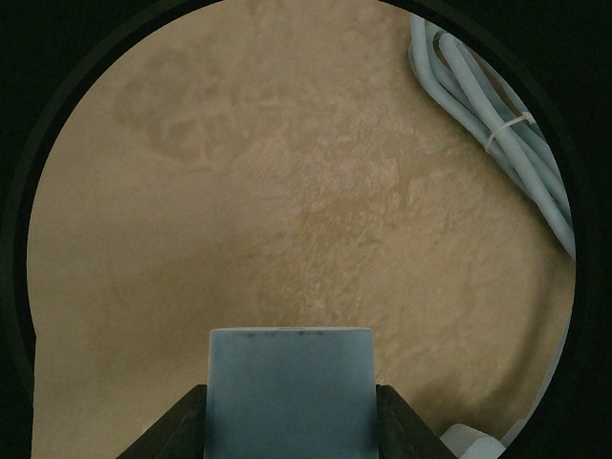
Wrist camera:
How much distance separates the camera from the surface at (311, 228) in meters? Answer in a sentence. The camera is 0.196 metres from the surface at (311, 228).
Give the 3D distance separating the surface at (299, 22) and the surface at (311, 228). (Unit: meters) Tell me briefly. Around 0.134 metres.
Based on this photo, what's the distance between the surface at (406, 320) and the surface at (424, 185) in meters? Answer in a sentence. It's about 0.075 metres.
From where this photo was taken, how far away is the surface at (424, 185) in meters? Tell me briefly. Roughly 0.205 metres from the viewpoint.
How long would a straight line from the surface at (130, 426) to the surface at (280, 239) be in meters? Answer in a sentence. They're about 0.111 metres apart.
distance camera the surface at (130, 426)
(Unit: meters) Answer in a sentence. The camera is 0.168 metres from the surface at (130, 426).
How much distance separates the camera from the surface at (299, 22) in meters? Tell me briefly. Close to 0.230 metres.
